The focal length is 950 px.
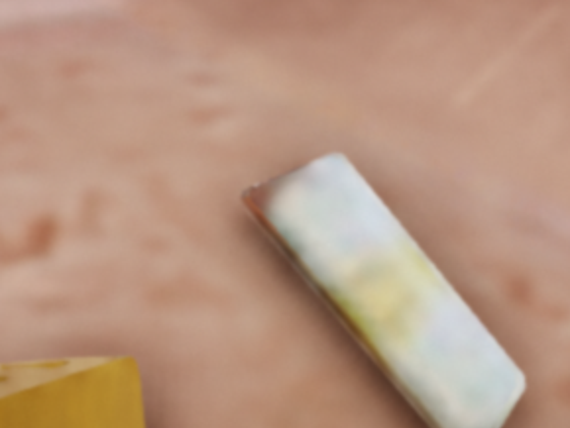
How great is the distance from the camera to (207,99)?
12.9 cm

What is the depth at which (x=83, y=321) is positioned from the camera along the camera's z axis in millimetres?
118

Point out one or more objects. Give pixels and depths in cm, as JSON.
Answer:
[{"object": "small pale chip", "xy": [364, 266], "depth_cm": 11.1}]

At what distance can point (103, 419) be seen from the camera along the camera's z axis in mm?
89

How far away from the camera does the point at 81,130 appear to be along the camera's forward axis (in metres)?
0.129

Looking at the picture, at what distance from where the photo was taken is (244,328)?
0.379 feet

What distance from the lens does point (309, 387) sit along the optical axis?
0.112 metres

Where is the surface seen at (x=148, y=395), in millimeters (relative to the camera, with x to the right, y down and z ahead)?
(-16, 21, 113)

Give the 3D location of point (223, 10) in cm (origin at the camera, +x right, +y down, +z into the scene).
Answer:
(-0.9, -2.9, 13.5)

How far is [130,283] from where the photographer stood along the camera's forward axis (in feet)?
0.392

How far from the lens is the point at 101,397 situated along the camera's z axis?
0.290 ft
